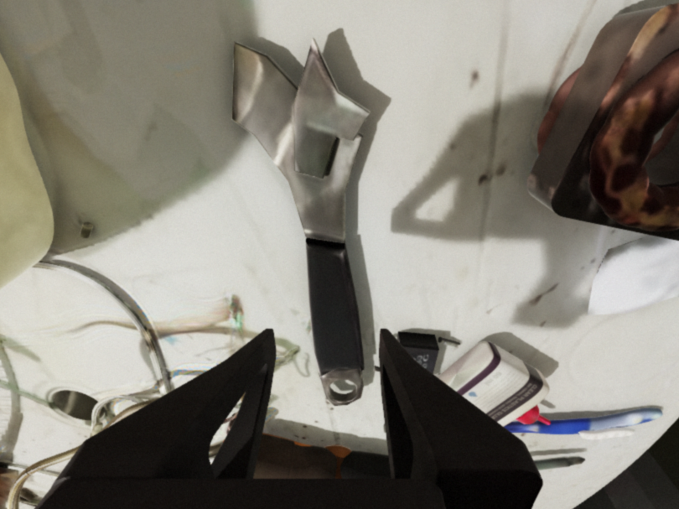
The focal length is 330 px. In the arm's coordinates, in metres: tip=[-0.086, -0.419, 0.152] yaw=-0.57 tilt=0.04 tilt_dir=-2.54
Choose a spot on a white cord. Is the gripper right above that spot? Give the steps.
White cord: pixel (54, 267)
Spot straight below the gripper: (334, 264)
Error right in the image ≈ -0.180 m
Error up in the image ≈ -0.011 m
Image right, in the arm's axes = (cos(yaw), sin(yaw)) = (cos(-0.57), sin(-0.57)) = (0.842, -0.540)
Image up, in the arm's axes = (-sin(yaw), cos(yaw)) = (0.540, 0.842)
Move = error right · image right + error up · image up = -0.180 · (0.842, -0.540) + (-0.011) · (0.540, 0.842) = (-0.158, 0.088) m
New position = tip + move = (-0.086, -0.419) + (-0.158, 0.088) = (-0.244, -0.331) m
Length of the move = √((-0.158)² + 0.088²) = 0.181 m
Lined up (within 0.02 m)? 0.181 ≥ 0.02, so no
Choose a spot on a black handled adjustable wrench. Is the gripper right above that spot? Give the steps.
Black handled adjustable wrench: pixel (322, 134)
Spot straight below the gripper: (334, 264)
Error right in the image ≈ -0.004 m
Error up in the image ≈ 0.071 m
Image right, in the arm's axes = (cos(yaw), sin(yaw)) = (cos(-0.57), sin(-0.57)) = (0.842, -0.540)
Image up, in the arm's axes = (-sin(yaw), cos(yaw)) = (0.540, 0.842)
Move = error right · image right + error up · image up = -0.004 · (0.842, -0.540) + 0.071 · (0.540, 0.842) = (0.035, 0.062) m
New position = tip + move = (-0.086, -0.419) + (0.035, 0.062) = (-0.051, -0.357) m
Length of the move = √(0.035² + 0.062²) = 0.071 m
Lined up (within 0.02 m)? 0.071 ≥ 0.02, so no
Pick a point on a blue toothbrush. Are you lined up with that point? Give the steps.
Blue toothbrush: pixel (588, 427)
Spot straight below the gripper: (334, 264)
Error right in the image ≈ 0.206 m
Error up in the image ≈ -0.157 m
Image right, in the arm's axes = (cos(yaw), sin(yaw)) = (cos(-0.57), sin(-0.57)) = (0.842, -0.540)
Image up, in the arm's axes = (-sin(yaw), cos(yaw)) = (0.540, 0.842)
Move = error right · image right + error up · image up = 0.206 · (0.842, -0.540) + (-0.157) · (0.540, 0.842) = (0.089, -0.243) m
New position = tip + move = (-0.086, -0.419) + (0.089, -0.243) = (0.003, -0.662) m
Length of the move = √(0.089² + (-0.243)²) = 0.259 m
Lined up (within 0.02 m)? 0.259 ≥ 0.02, so no
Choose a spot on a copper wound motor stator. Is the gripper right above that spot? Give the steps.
Copper wound motor stator: pixel (607, 172)
Spot straight below the gripper: (334, 264)
Error right in the image ≈ 0.112 m
Error up in the image ≈ 0.063 m
Image right, in the arm's axes = (cos(yaw), sin(yaw)) = (cos(-0.57), sin(-0.57)) = (0.842, -0.540)
Image up, in the arm's axes = (-sin(yaw), cos(yaw)) = (0.540, 0.842)
Move = error right · image right + error up · image up = 0.112 · (0.842, -0.540) + 0.063 · (0.540, 0.842) = (0.128, -0.007) m
New position = tip + move = (-0.086, -0.419) + (0.128, -0.007) = (0.042, -0.426) m
Length of the move = √(0.128² + (-0.007)²) = 0.128 m
Lined up (within 0.02 m)? 0.128 ≥ 0.02, so no
